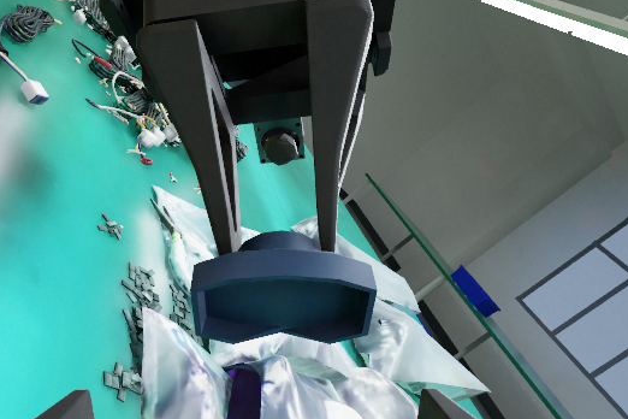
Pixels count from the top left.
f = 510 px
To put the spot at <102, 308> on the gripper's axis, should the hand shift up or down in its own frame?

down

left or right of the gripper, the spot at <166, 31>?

left

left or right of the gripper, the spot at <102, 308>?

left

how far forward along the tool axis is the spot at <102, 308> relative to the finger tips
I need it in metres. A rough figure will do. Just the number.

0.24

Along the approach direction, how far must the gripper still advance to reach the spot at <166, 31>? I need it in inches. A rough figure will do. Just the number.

3

